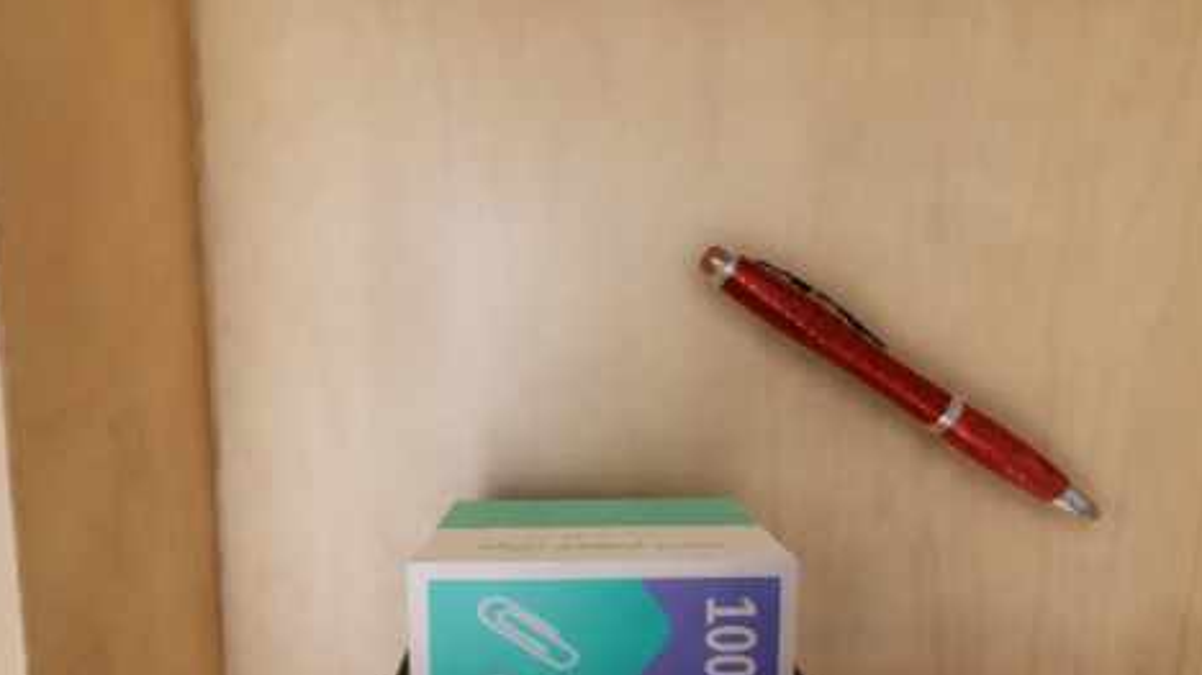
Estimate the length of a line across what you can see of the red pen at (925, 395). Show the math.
Physical size ≈ 13.4 cm
Opposite edges: (706, 250), (1101, 513)
Apparent size = √((1101 − 706)² + (513 − 250)²) = 475 px
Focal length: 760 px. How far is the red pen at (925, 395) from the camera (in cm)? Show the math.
Distance from the camera = focal length × physical size ÷ apparent size = 760 × 13.4 ÷ 475 = 21.4 cm
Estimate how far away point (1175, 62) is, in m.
0.209
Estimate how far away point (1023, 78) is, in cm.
20.9
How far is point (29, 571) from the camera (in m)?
0.145
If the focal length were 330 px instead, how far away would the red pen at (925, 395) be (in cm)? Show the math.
Distance from the camera = focal length × physical size ÷ apparent size = 330 × 13.4 ÷ 475 = 9.3 cm
